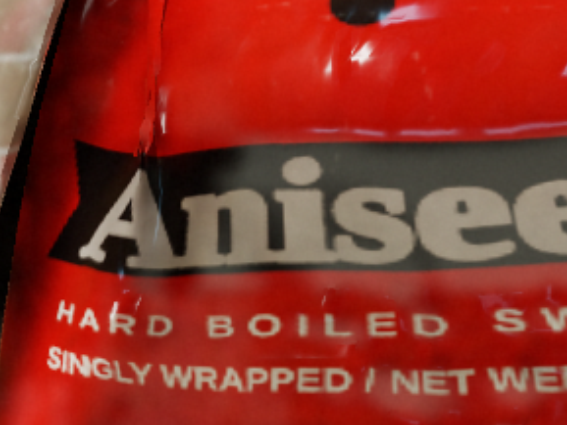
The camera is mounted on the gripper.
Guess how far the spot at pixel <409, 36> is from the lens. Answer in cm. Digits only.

8.8

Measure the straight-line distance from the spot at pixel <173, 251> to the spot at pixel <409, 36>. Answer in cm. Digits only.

3.4

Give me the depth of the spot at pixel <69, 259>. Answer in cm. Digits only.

9.8

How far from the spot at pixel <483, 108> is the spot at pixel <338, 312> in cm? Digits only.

2.7

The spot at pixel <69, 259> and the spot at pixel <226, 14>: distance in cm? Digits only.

3.3

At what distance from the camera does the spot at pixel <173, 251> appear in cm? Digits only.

9.3

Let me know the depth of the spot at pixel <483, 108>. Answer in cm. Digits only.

8.9

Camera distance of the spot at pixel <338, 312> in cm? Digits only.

8.3

